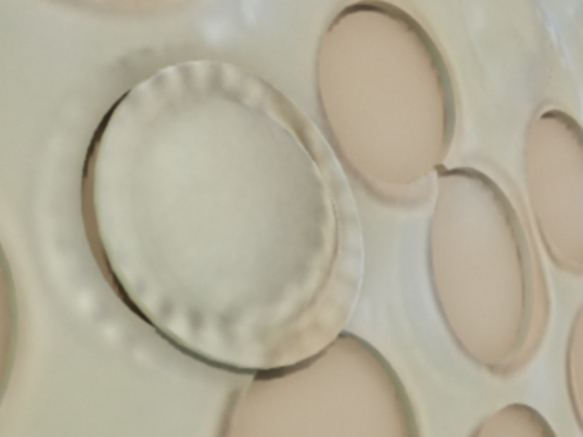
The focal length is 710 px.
<question>How far from the camera would you say the pale round dough disc seen at (244, 264) is?</question>
<answer>approx. 10.2 cm</answer>
<question>Need to know how much deeper the point at (333, 184) is than the point at (151, 379).</question>
<answer>approx. 2.4 cm</answer>
<question>Which is farther out, the point at (39, 181) or the point at (413, 387)?</question>
<answer>the point at (413, 387)</answer>
